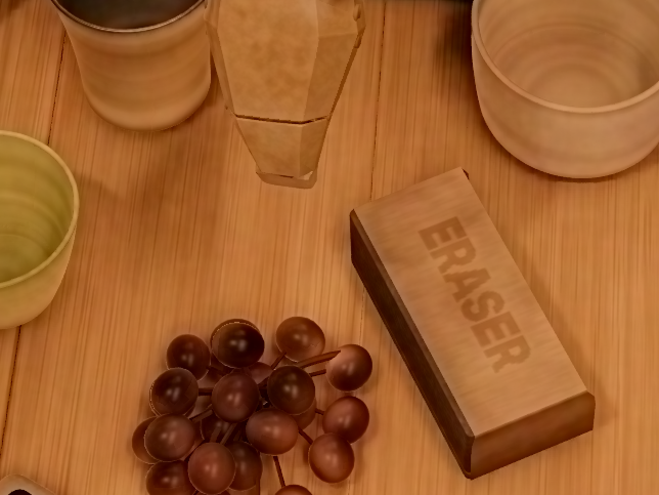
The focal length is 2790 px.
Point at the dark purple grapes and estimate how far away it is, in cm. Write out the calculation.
Location: (233, 346)
Edge pixels: (140, 423), (369, 423)
Apparent span = 369 − 140 = 229 px
Actual span ≈ 9.8 cm
Distance from the camera = focal length × actual span / apparent span = 2790 × 9.8 / 229 = 119.4 cm
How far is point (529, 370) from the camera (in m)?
1.177
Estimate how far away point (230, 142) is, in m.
1.298
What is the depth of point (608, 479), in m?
1.193
